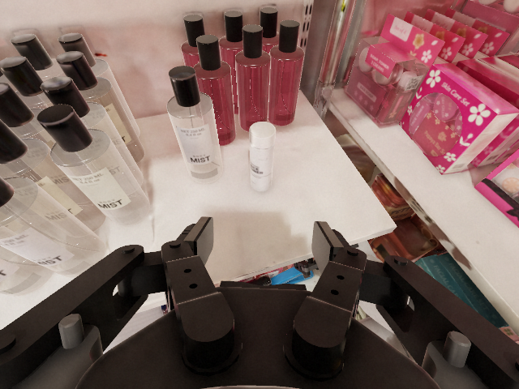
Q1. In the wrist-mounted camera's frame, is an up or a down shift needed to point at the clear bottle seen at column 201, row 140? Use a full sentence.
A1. For the fingers to point right at the clear bottle seen at column 201, row 140, the wrist-cam view says move up.

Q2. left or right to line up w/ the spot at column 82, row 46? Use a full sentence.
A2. With respect to the fingers, the spot at column 82, row 46 is located on the left.

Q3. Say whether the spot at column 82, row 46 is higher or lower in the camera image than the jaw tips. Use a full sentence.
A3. In the camera image, the spot at column 82, row 46 appears higher than the jaw tips.

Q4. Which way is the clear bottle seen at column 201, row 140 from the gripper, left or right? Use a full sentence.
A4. In the photo, the clear bottle seen at column 201, row 140 is found to the left of the gripper.

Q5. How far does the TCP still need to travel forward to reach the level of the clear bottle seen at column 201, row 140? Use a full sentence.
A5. Depth-wise, along the approach, the clear bottle seen at column 201, row 140 lies in front of the fingers by 6.4 in.

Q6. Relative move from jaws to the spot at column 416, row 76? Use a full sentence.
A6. Seen from the gripper's frame, the fingertips reach the spot at column 416, row 76 by moving 9.8 in right, 5.8 in up and 11.5 in forward.

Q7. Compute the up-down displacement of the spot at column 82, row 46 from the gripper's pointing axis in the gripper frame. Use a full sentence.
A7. In the gripper frame, the vertical correction needed to align with the spot at column 82, row 46 is 6.6 in up.

